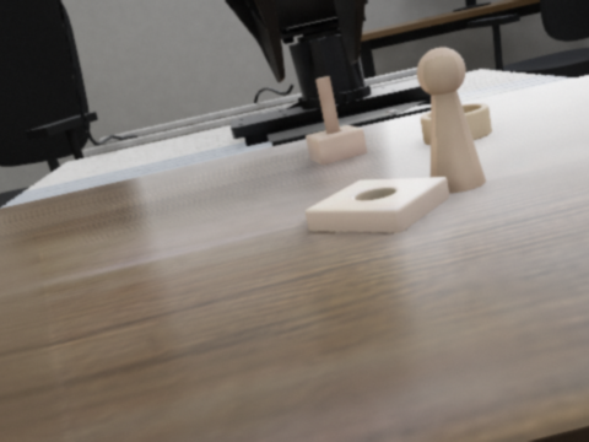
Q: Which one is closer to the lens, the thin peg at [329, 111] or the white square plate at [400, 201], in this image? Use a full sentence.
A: Of the thin peg at [329, 111] and the white square plate at [400, 201], the shallower in depth is the white square plate.
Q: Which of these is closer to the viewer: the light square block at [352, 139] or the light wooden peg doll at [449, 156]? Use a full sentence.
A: Between the light wooden peg doll at [449, 156] and the light square block at [352, 139], the nearer to the camera turns out to be the light wooden peg doll.
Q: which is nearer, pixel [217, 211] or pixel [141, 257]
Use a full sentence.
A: In the depth comparison of pixel [217, 211] and pixel [141, 257], the closer one is pixel [141, 257].
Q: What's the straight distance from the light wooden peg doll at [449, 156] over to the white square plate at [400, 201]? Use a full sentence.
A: The light wooden peg doll at [449, 156] and the white square plate at [400, 201] sit about 4.2 cm from each other.
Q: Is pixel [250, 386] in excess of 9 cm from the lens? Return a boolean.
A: true
